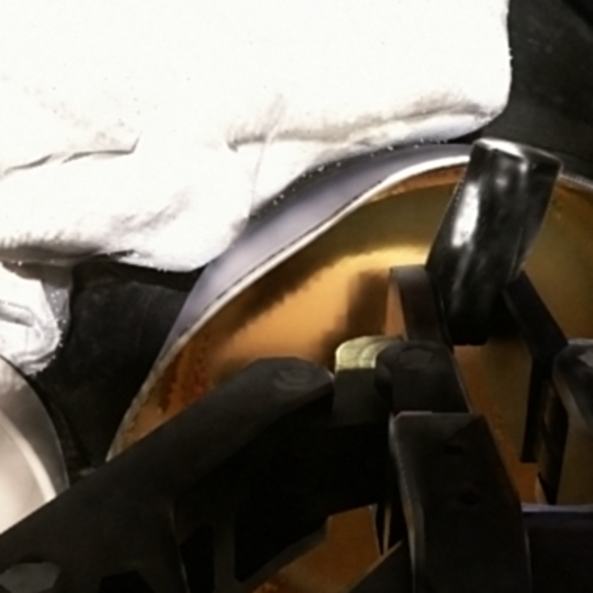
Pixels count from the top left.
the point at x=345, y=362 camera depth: 0.135 meters
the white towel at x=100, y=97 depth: 0.266 meters
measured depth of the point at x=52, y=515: 0.092 meters
